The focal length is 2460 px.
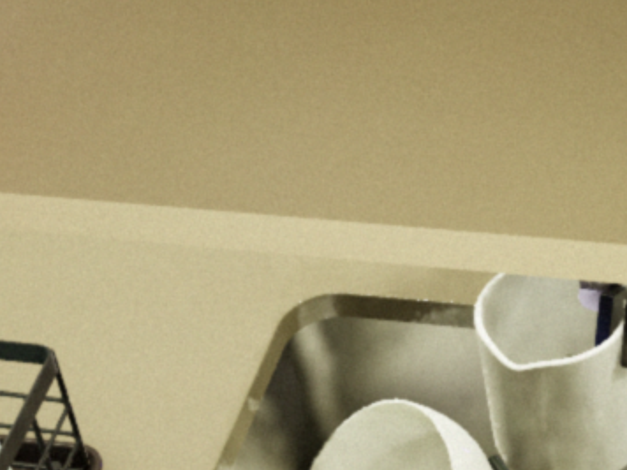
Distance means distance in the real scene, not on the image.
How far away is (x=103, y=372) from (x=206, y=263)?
10.7 centimetres

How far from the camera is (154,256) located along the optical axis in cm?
155.0

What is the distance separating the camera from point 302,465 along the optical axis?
5.111 feet

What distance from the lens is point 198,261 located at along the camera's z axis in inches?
60.59

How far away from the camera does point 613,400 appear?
4.145 feet

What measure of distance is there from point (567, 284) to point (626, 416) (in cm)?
7.6

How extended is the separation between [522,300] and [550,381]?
0.243ft

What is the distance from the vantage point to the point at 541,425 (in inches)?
49.87

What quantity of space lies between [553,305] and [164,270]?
315 millimetres

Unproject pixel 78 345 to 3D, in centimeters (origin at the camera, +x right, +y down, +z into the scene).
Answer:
(-14.3, 6.8, 149.8)

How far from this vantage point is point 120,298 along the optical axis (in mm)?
1524

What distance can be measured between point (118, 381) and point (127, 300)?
7.1 cm

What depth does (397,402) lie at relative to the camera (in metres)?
1.494

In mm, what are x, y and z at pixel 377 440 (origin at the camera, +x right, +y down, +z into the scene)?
(40, 129, 1544)

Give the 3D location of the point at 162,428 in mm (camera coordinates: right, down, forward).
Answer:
(-88, 113, 1432)

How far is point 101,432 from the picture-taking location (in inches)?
56.62

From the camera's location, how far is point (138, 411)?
144.7cm
